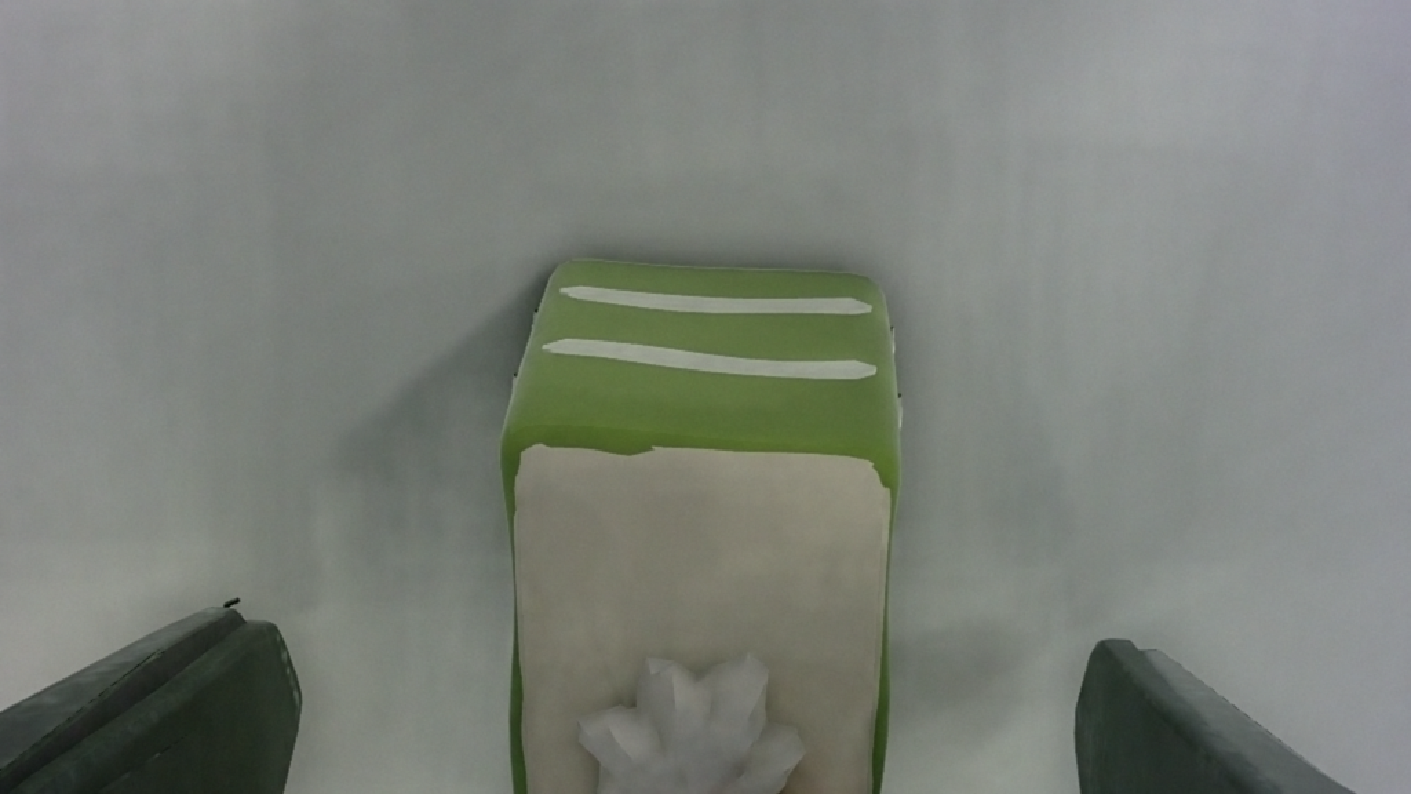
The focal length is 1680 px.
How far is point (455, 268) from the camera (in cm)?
14.5
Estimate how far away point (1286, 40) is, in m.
0.134
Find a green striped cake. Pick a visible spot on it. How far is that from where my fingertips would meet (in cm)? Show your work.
Where the fingertips would meet: at (673, 600), depth ≈ 14.1 cm
Green striped cake: at (685, 470), depth ≈ 11.3 cm
Ahead = object depth - fingertip depth = 11.3 - 14.1 = -2.8 cm
Right of the fingertips ≈ 0.1 cm
Down from the fingertips ≈ -1.2 cm
Straight-line distance = √(ahead² + right² + down²) = √((-2.8)² + 0.1² + (-1.2)²) = 3.0 cm
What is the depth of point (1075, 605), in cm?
15.9
